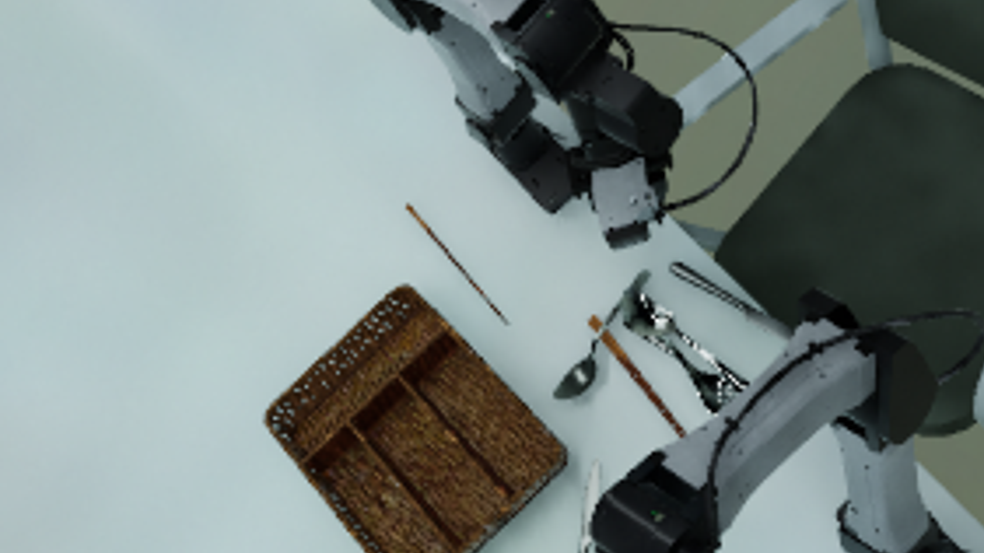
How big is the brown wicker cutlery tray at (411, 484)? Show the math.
Actual span ≈ 24.7 cm
Edges: (335, 514), (490, 368)
Span in pixels = √((490 - 335)² + (514 - 368)²) = 213 px
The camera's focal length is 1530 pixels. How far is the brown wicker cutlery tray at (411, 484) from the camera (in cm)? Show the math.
Depth = focal length × actual span / span in pixels = 1530 × 24.7 / 213 = 177.4 cm
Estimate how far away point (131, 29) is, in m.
2.264
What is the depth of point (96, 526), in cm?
190.9
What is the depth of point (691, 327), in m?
1.746
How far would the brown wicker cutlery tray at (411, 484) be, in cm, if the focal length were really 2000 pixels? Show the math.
Depth = focal length × actual span / span in pixels = 2000 × 24.7 / 213 = 231.9 cm
